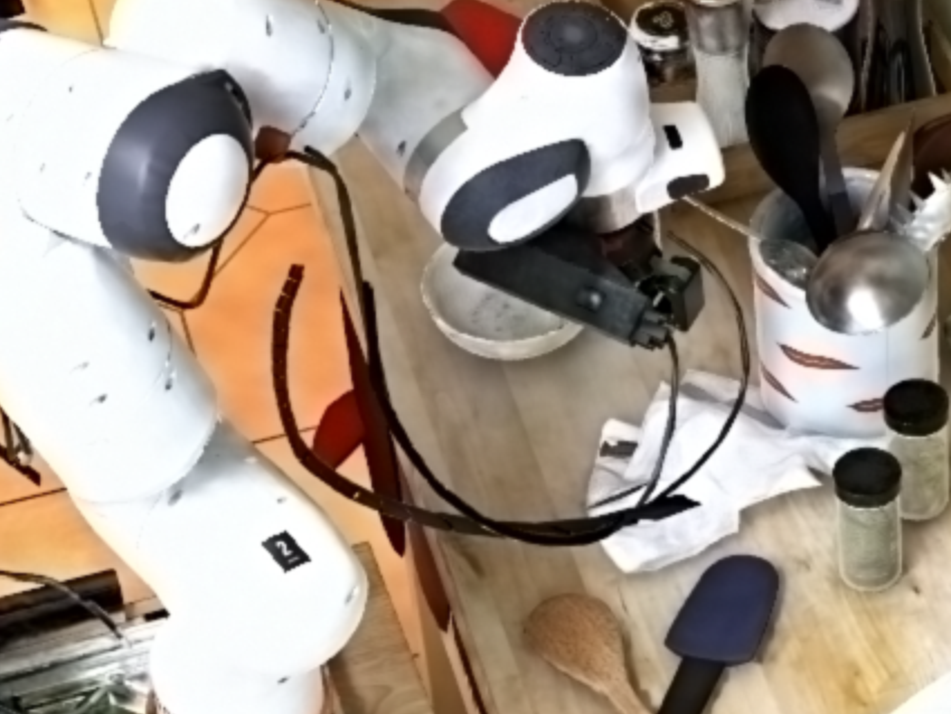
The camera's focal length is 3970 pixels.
Between the wooden spoon at (560,621) and the metal ladle at (869,262), the distance is 1.2 ft.
The true width of the metal ladle is 0.3 ft.
